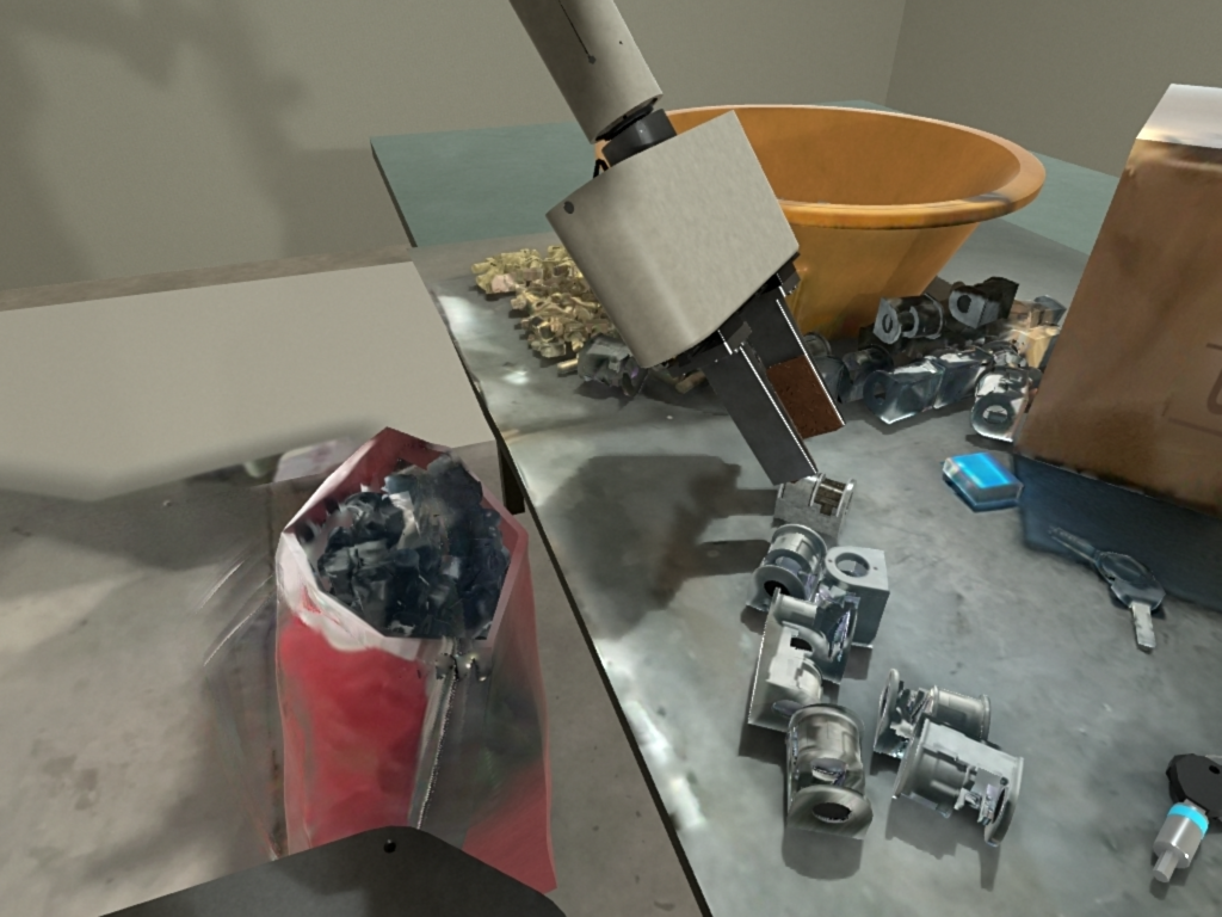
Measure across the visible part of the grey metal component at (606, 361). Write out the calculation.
True size: about 5.2 cm
Edge pixels: (579, 352), (647, 375)
Size in the image = sqrt((647 - 579)^2 + (375 - 352)^2) = 72 px
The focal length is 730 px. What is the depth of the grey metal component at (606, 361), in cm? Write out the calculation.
Distance = focal length * true size / size in the image = 730 * 5.2 / 72 = 52.7 cm
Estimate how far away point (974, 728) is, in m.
0.282
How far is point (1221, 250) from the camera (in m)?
0.361
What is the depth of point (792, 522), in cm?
41.6
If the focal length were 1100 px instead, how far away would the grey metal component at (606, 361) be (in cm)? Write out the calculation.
Distance = focal length * true size / size in the image = 1100 * 5.2 / 72 = 79.4 cm
